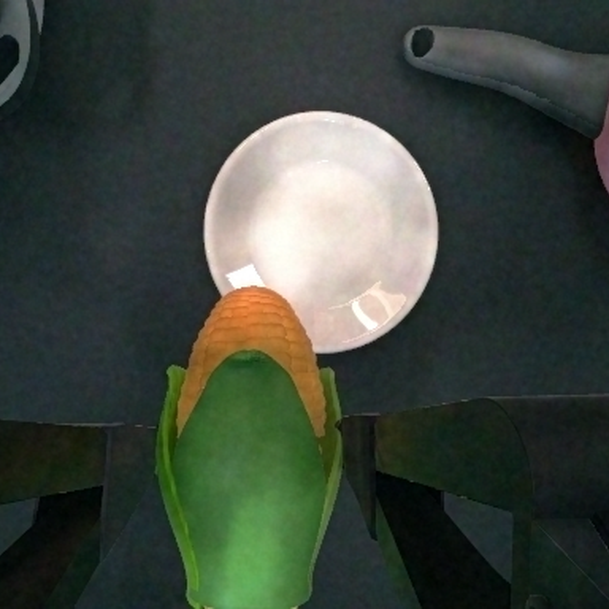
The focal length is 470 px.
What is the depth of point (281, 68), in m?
0.20
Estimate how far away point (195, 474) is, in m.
0.10
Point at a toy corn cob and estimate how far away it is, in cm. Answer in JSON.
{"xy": [252, 470], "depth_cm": 9.6}
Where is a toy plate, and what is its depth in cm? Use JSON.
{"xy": [308, 240], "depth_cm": 20.2}
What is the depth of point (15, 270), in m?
0.19
